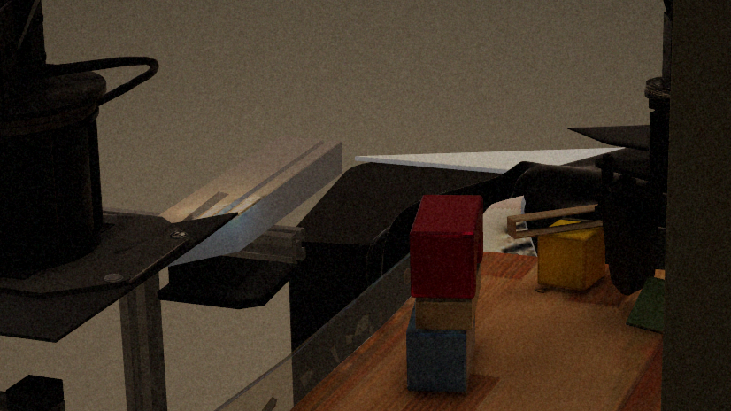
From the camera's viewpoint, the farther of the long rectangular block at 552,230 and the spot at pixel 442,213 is the long rectangular block at 552,230.
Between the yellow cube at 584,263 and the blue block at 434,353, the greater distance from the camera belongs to the yellow cube.
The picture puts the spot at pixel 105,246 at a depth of 33 inches.
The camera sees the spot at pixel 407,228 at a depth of 43 inches.
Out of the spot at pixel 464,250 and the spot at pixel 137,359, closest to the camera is the spot at pixel 464,250.
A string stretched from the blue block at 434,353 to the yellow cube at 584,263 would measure 6 inches.
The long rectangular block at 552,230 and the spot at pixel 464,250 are 6 inches apart.
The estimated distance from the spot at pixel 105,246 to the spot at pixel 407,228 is 12 inches.
